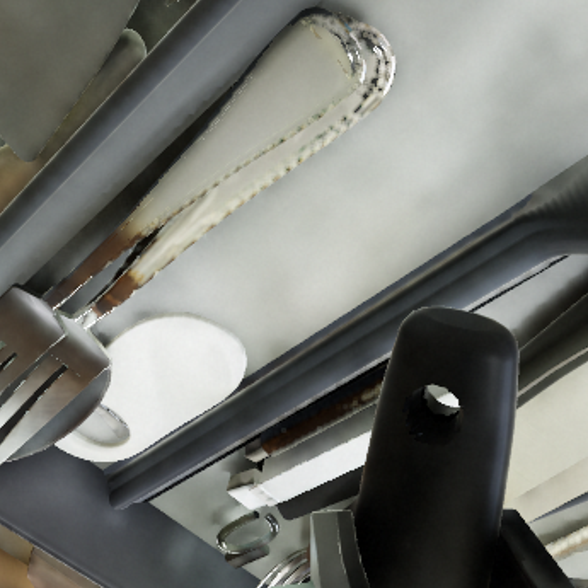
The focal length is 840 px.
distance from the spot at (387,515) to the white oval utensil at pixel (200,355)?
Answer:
Around 0.175 meters.
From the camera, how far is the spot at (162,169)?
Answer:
Around 0.273 meters.
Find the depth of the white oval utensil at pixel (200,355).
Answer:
Around 0.314 meters.
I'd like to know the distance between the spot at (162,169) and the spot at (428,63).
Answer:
Around 0.088 meters.
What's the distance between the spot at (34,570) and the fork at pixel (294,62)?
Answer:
Around 0.256 meters.
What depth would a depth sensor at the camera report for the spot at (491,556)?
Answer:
Around 0.147 meters.
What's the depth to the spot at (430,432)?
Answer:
Around 0.139 meters.
